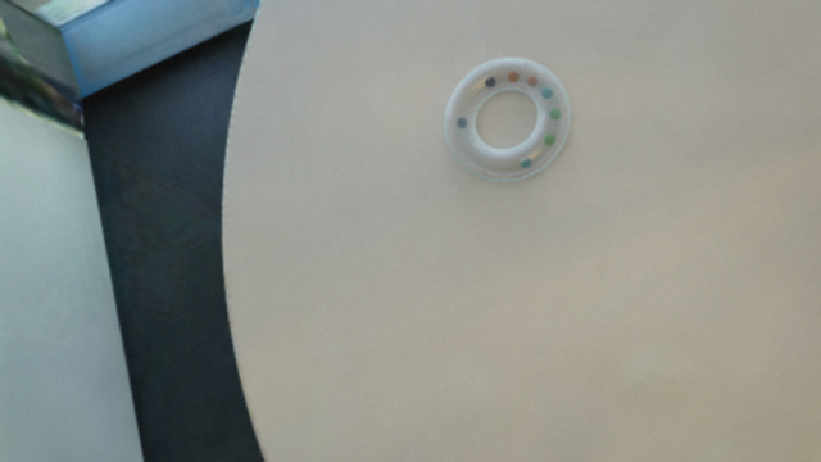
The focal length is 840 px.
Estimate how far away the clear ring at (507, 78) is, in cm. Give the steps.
Physical size ≈ 8.2 cm
Edges: (462, 165), (552, 74)
Size in the image = √((552 − 462)² + (165 − 74)²) = 128 px
Depth = focal length × physical size ÷ size in the image = 840 × 8.2 ÷ 128 = 53.8 cm
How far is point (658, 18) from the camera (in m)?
0.55
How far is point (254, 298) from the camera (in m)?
0.60
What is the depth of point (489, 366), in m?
0.54
